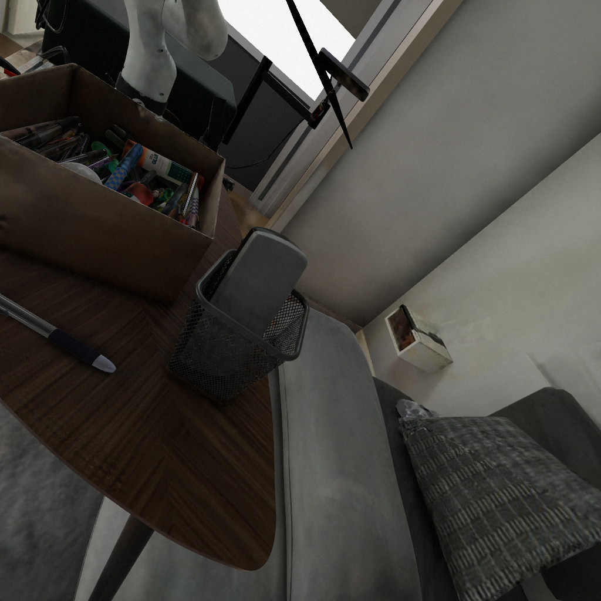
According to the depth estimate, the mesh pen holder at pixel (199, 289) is 23.5 cm from the camera.
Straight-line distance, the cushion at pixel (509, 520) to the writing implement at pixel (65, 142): 121.7 cm.
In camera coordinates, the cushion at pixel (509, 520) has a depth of 83.5 cm.
